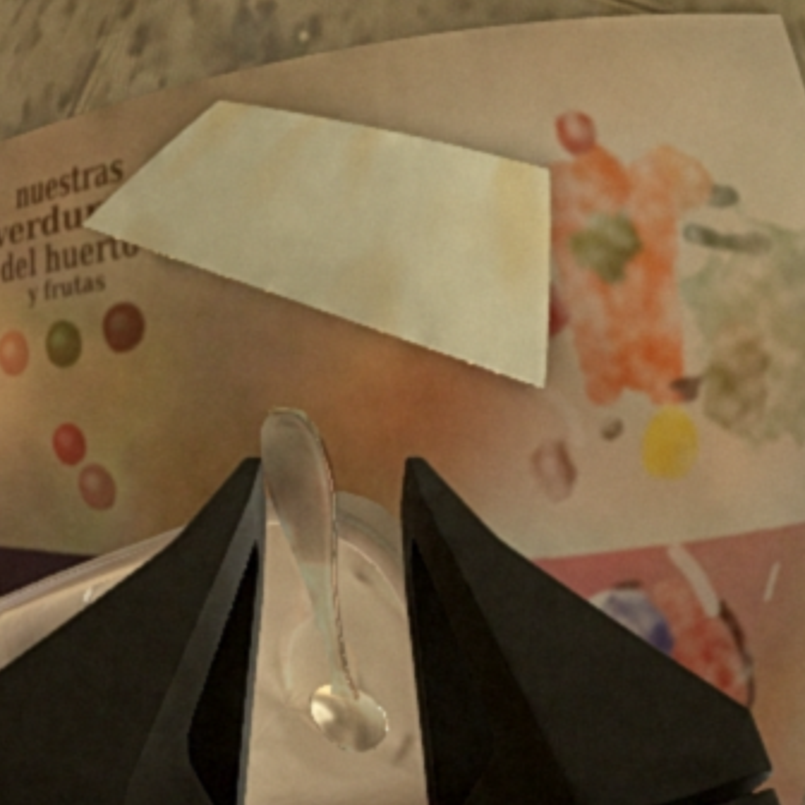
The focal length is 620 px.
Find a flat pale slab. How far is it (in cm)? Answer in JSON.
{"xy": [370, 228], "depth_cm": 16.6}
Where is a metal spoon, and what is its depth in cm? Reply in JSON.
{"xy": [298, 444], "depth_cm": 10.2}
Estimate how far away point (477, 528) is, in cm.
7.7
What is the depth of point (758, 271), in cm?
14.0
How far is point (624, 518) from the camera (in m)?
0.148
